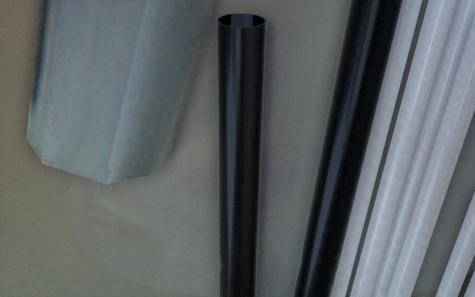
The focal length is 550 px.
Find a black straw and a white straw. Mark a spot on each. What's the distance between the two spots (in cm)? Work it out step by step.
Black straw: pixel (244, 130), depth ≈ 13.4 cm
White straw: pixel (436, 183), depth ≈ 14.3 cm
Offset in the image plane ≈ 5.2 cm
Depth offset = 14.3 - 13.4 = 0.9 cm
Total distance = √(offset in the image plane² + depth offset²) = √(5.2² + 0.9²) = 5.3 cm
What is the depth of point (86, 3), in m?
0.110
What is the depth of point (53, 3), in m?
0.114
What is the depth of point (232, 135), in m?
0.135
